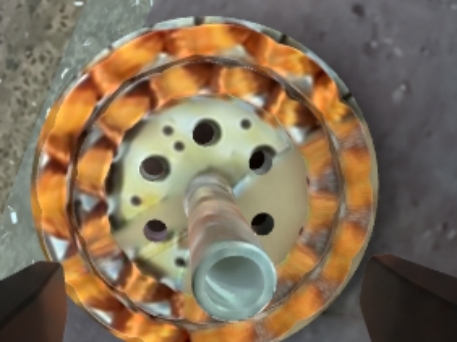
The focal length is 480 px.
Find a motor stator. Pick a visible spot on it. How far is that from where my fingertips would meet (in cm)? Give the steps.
Where the fingertips would meet: at (217, 292), depth ≈ 7.7 cm
Motor stator: at (183, 273), depth ≈ 16.3 cm
Forward = object depth - fingertip depth = 16.3 - 7.7 = 8.6 cm
Right of the fingertips ≈ -0.3 cm
Down from the fingertips ≈ 2.6 cm
Total distance = √(forward² + right² + down²) = √(8.6² + (-0.3)² + 2.6²) = 9.0 cm
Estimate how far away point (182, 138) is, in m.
0.16
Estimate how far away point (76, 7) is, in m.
1.29
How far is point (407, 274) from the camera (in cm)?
6.3
